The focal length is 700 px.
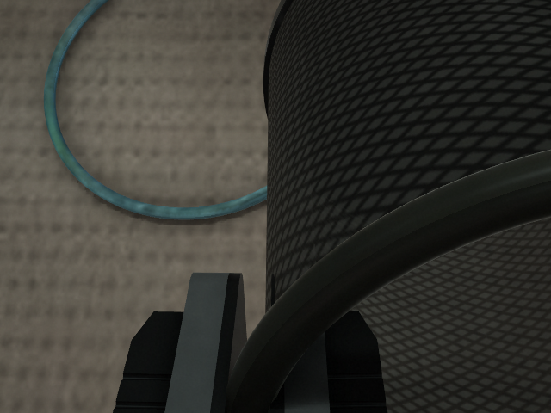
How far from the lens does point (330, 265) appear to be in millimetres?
66

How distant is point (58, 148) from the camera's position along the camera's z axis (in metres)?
0.291

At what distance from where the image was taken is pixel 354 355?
0.288 ft

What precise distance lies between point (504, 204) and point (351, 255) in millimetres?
14

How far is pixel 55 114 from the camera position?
299 mm

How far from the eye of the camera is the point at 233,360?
8.7 centimetres

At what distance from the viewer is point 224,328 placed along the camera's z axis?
0.283ft

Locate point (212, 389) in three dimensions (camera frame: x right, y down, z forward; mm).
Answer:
(-7, 21, 79)

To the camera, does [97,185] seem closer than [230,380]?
No

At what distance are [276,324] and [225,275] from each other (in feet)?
0.083

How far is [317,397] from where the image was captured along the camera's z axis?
0.256 ft

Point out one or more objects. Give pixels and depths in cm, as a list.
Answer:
- blue ring [52, 74]: 30.4 cm

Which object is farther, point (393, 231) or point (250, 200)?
point (250, 200)

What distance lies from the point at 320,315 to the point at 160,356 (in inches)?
1.16

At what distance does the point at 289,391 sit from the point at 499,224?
0.033 m

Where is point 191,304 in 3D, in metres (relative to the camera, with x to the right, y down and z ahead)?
(-0.011, 0.013, 0.090)

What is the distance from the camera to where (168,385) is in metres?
0.085
